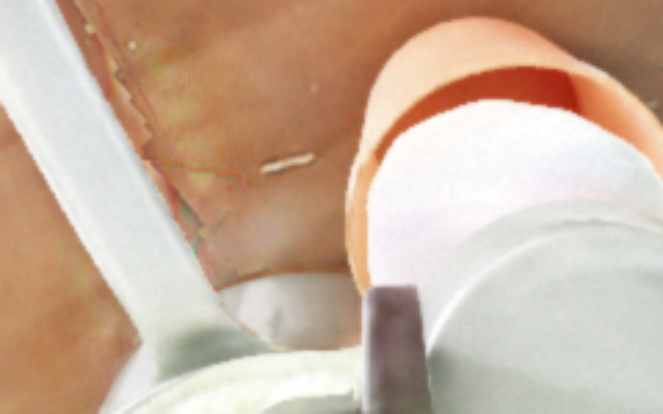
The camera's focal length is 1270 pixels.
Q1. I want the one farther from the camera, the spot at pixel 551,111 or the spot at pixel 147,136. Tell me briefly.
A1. The spot at pixel 147,136 is more distant.

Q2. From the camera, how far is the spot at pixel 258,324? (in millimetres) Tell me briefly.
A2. 338 millimetres, roughly.

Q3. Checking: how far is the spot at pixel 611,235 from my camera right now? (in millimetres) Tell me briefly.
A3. The depth is 143 millimetres.

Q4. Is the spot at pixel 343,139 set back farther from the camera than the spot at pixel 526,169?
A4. yes

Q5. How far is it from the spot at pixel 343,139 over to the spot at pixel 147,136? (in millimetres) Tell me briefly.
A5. The distance is about 56 millimetres.

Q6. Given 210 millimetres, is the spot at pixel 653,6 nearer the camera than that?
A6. no

